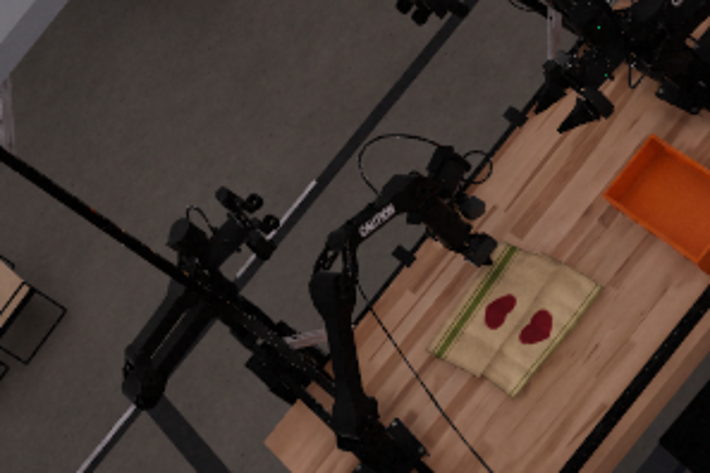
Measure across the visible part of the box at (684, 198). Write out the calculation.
Real span ≈ 16.0 cm
Endpoints: (656, 238), (707, 167)
Apparent span = √((707 - 656)² + (238 - 167)²) = 87 px
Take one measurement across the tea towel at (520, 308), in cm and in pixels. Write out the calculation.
Real span ≈ 27.3 cm
Endpoints: (473, 375), (556, 258)
Apparent span = √((556 - 473)² + (375 - 258)²) = 143 px
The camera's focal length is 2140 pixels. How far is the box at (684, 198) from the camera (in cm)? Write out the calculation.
Distance = focal length × real span / apparent span = 2140 × 16.0 / 87 = 393.6 cm
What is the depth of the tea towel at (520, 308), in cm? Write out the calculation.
Distance = focal length × real span / apparent span = 2140 × 27.3 / 143 = 408.5 cm
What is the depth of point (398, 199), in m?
3.942
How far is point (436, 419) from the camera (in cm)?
403.9
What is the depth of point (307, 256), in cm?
590.7
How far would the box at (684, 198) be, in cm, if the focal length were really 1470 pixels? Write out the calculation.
Distance = focal length × real span / apparent span = 1470 × 16.0 / 87 = 270.3 cm
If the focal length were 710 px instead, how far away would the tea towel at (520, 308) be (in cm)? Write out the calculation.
Distance = focal length × real span / apparent span = 710 × 27.3 / 143 = 135.5 cm
